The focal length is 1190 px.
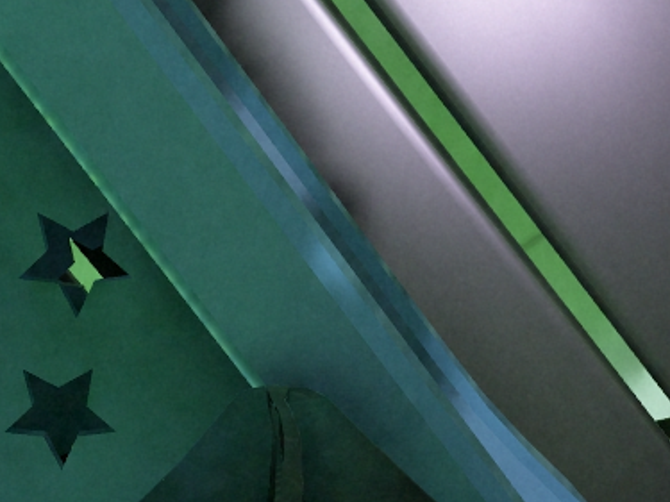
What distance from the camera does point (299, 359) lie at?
4.04 inches

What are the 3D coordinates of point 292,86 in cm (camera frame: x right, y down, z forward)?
(-0.7, -2.5, 18.2)

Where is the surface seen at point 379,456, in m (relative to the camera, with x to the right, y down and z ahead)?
(0.003, 0.013, 0.076)

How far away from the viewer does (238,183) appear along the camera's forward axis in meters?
0.099

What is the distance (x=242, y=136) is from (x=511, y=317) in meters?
0.101

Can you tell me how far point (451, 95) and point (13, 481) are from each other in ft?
0.290

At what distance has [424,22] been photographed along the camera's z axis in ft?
0.593

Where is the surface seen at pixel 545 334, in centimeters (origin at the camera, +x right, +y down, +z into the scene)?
(3.4, 1.3, 19.3)

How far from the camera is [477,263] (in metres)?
0.190

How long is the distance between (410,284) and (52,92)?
0.334 ft

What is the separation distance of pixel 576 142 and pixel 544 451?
0.051 metres

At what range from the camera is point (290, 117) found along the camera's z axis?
0.599 ft

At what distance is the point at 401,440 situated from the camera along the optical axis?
10.5 centimetres

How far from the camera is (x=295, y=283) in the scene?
0.101 metres

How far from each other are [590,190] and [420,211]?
0.087 feet

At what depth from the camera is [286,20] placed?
17.9 centimetres

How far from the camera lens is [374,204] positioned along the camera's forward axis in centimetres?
18.7

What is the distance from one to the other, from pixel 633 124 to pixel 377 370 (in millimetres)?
98
